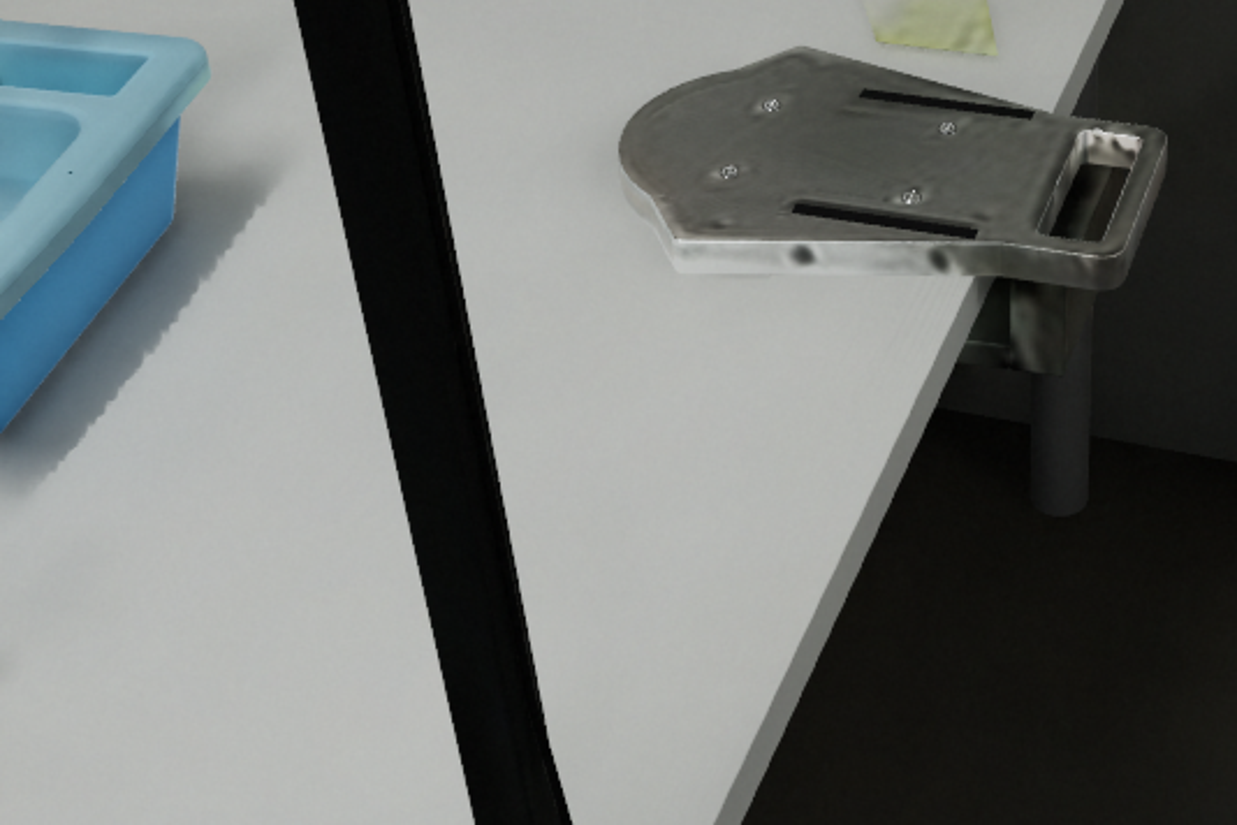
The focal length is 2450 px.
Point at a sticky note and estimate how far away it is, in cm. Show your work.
Location: (941, 8)
Endpoints: (866, 16), (989, 16)
Apparent size = 989 - 866 = 123 px
True size: about 7.1 cm
Depth = focal length * true size / apparent size = 2450 * 7.1 / 123 = 141.4 cm
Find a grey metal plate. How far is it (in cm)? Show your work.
Location: (950, 181)
Endpoints: (618, 149), (1129, 268)
Apparent size = sqrt((1129 - 618)^2 + (268 - 149)^2) = 525 px
True size: about 27.7 cm
Depth = focal length * true size / apparent size = 2450 * 27.7 / 525 = 129.3 cm
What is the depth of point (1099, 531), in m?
2.026
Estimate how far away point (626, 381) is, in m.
1.160
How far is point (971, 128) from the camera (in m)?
1.283
